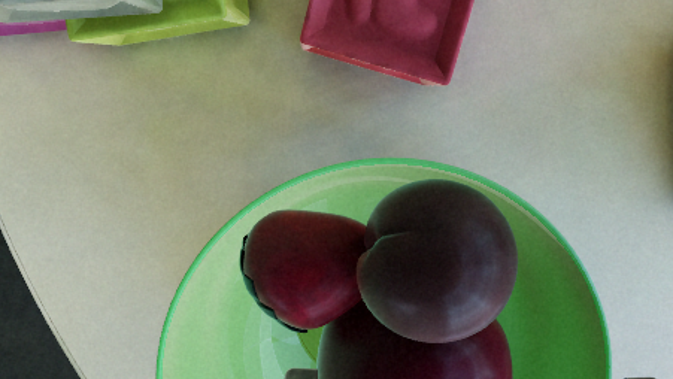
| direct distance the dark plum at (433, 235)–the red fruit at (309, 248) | 2.0 inches |
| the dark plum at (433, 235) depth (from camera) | 8.9 inches |
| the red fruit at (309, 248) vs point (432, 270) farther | The red fruit at (309, 248) |
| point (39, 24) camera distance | 12.1 inches |
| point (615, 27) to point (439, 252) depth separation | 3.6 inches |
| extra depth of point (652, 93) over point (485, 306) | 3.5 inches |
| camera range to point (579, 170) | 12.8 inches |
